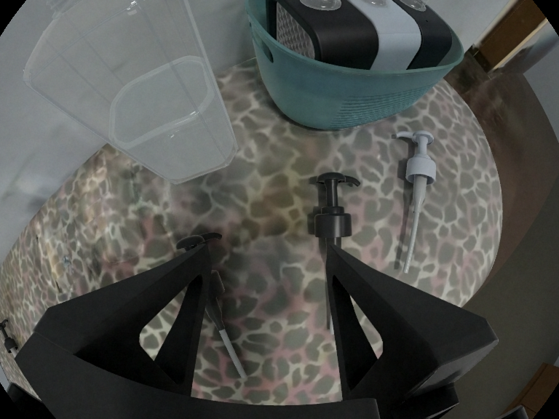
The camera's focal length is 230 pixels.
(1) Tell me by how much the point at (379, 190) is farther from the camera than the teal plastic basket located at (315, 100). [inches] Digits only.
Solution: 2
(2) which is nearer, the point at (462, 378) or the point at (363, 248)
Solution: point at (363, 248)
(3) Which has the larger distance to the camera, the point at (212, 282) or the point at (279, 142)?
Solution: point at (279, 142)
